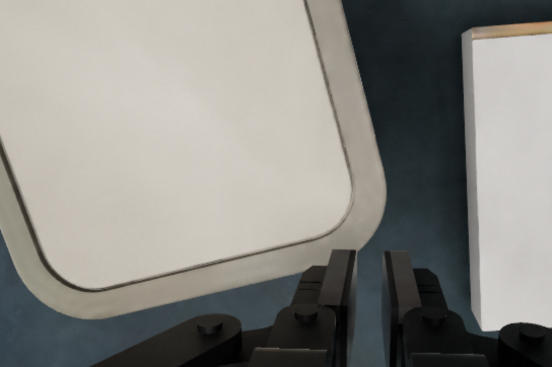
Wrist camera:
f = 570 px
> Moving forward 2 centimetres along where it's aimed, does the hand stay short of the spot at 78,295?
yes
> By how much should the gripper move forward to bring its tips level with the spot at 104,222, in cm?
approximately 4.6 centimetres
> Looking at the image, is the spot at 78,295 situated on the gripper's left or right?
left
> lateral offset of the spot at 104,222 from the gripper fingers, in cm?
left 9.4 centimetres
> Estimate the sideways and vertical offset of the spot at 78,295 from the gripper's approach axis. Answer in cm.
left 10.5 centimetres; down 2.4 centimetres
